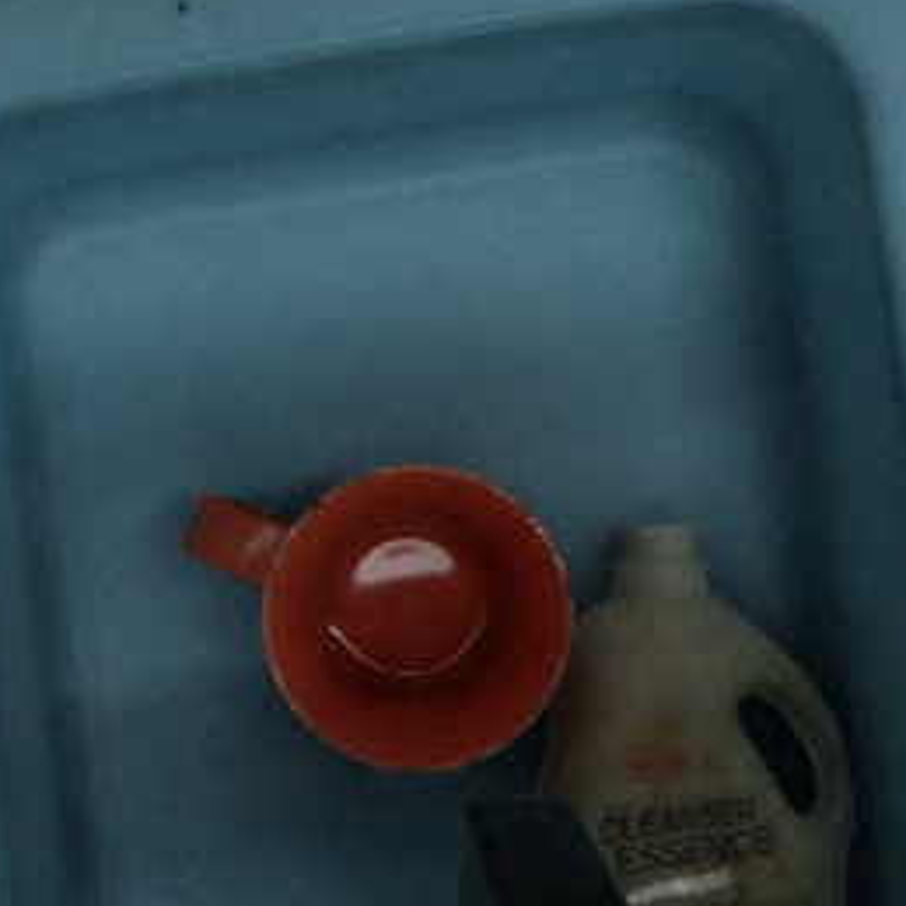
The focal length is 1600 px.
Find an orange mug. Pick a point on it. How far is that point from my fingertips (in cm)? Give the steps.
Where the fingertips would meet: pixel (507, 876), depth: about 16.7 cm
Orange mug: pixel (459, 603), depth: about 33.5 cm
Forward = object depth - fingertip depth = 33.5 - 16.7 = 16.8 cm
Right of the fingertips: about 1.9 cm
Down from the fingertips: about -2.2 cm
Distance = sqrt(forward^2 + right^2 + down^2) = sqrt(16.8^2 + 1.9^2 + (-2.2)^2) = 17.0 cm
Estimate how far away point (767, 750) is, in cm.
32.8
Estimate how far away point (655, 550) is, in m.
0.31
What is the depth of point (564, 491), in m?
0.33
